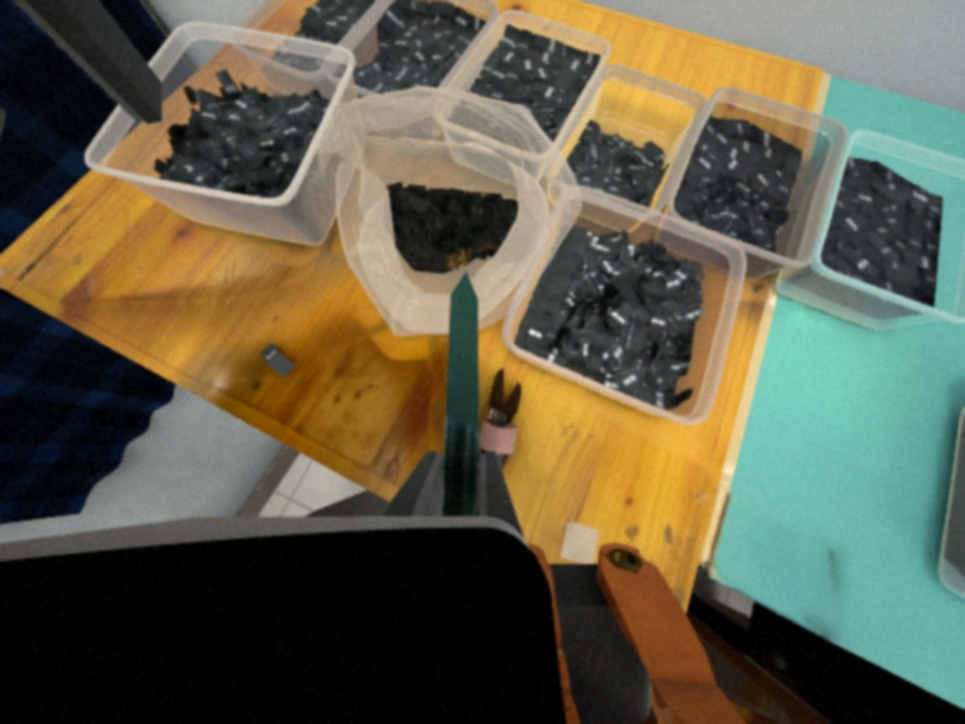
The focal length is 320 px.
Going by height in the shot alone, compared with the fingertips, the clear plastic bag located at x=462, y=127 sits higher.
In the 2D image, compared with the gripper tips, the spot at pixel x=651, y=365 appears higher.
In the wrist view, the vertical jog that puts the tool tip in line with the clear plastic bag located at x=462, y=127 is 20.7 cm up.
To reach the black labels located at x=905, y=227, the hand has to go right.
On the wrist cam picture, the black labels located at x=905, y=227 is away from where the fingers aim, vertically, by 15.6 cm up.
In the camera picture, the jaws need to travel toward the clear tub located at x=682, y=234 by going up.
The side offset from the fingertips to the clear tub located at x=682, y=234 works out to 17.5 cm right.
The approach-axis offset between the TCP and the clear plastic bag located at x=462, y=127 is 11.3 cm.
